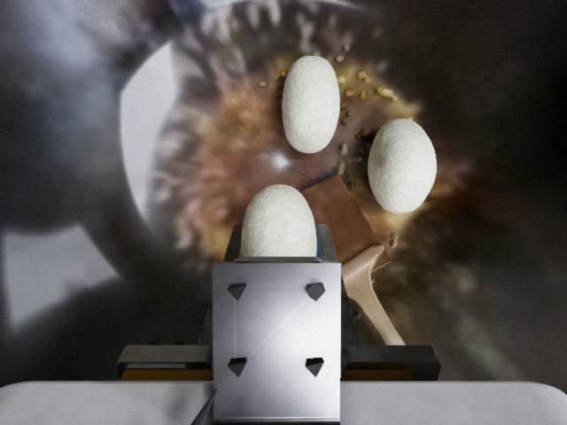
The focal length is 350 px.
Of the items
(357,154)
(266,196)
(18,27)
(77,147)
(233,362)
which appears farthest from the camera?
(357,154)

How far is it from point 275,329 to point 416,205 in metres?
0.180

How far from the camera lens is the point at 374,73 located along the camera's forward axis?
26.4 cm

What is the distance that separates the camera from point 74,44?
0.205 metres

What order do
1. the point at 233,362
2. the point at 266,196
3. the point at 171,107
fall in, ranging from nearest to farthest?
1. the point at 233,362
2. the point at 266,196
3. the point at 171,107

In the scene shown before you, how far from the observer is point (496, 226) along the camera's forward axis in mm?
243

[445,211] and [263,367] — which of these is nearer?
[263,367]

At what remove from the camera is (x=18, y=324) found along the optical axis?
176mm

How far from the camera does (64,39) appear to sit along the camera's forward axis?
0.201 meters

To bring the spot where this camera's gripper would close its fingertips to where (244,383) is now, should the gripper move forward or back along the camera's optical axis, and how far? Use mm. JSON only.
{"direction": "back", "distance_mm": 118}

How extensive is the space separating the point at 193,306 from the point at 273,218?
119 millimetres

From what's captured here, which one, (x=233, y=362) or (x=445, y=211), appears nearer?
(x=233, y=362)

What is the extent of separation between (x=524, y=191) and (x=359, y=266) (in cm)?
12.2

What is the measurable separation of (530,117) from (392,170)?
10.3cm

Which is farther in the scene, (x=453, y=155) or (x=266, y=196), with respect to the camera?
(x=453, y=155)

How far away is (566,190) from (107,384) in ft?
0.864

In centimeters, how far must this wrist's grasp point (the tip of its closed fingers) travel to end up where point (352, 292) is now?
6.4

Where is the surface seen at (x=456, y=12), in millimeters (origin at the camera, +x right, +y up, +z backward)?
(116, 133, -236)

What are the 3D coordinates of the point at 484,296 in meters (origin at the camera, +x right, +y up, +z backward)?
(0.132, -0.055, -0.233)

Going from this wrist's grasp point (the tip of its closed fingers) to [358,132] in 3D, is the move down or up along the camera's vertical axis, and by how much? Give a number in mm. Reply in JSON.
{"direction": "up", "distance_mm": 77}

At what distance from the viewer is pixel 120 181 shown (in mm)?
234

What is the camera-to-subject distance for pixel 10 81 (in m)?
0.186

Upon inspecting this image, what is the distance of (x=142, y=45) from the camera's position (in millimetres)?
229

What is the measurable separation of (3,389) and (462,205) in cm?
26.5

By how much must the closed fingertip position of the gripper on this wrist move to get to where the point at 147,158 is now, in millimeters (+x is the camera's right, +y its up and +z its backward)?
(-92, 52, -50)

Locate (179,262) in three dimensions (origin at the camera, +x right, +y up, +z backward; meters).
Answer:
(-0.072, -0.035, -0.244)

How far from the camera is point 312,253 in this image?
0.516 ft
